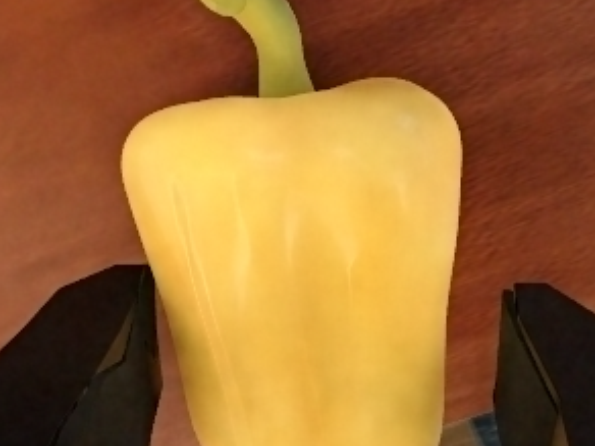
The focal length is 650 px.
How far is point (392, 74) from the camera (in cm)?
11.5
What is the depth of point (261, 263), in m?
0.08
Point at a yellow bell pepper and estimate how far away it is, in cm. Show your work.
Pixel: (265, 216)
Endpoints: (134, 217), (455, 240)
Apparent size = sqrt((455 - 134)^2 + (240 - 217)^2) = 322 px
Actual size ≈ 4.0 cm
Depth = focal length * actual size / apparent size = 650 * 4.0 / 322 = 8.1 cm
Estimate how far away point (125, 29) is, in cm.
11.4
